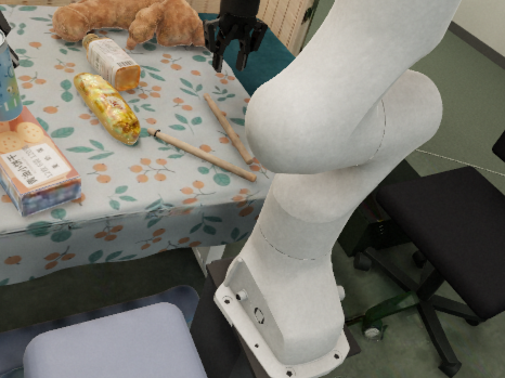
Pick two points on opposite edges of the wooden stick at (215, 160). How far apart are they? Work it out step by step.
Physical span ~ 23.5 cm
Endpoints: (147, 128), (255, 179)
Span in the image = sqrt((255 - 147)**2 + (179 - 128)**2) = 119 px
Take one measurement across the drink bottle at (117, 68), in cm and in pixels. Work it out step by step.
Physical span ~ 14.3 cm
Endpoints: (89, 40), (136, 87)
Span in the image = sqrt((136 - 89)**2 + (87 - 40)**2) = 66 px
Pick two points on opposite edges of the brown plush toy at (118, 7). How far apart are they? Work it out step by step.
Physical span ~ 31.2 cm
Endpoints: (69, 3), (198, 15)
Span in the image = sqrt((198 - 69)**2 + (15 - 3)**2) = 130 px
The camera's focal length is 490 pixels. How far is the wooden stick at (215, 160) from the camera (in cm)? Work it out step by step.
Depth = focal length * physical span / span in the image = 490 * 23.5 / 119 = 96.8 cm
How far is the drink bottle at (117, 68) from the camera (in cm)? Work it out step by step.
Depth = focal length * physical span / span in the image = 490 * 14.3 / 66 = 106.2 cm
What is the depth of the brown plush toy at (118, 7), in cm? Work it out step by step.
Depth = focal length * physical span / span in the image = 490 * 31.2 / 130 = 117.6 cm
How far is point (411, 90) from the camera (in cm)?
54.3
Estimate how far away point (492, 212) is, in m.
1.572
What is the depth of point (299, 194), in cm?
59.6
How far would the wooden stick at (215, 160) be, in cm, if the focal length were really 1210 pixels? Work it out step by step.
Depth = focal length * physical span / span in the image = 1210 * 23.5 / 119 = 238.9 cm
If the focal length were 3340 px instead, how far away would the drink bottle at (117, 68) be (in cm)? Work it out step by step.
Depth = focal length * physical span / span in the image = 3340 * 14.3 / 66 = 723.7 cm
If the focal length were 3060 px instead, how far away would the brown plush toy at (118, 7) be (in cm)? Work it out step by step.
Depth = focal length * physical span / span in the image = 3060 * 31.2 / 130 = 734.4 cm
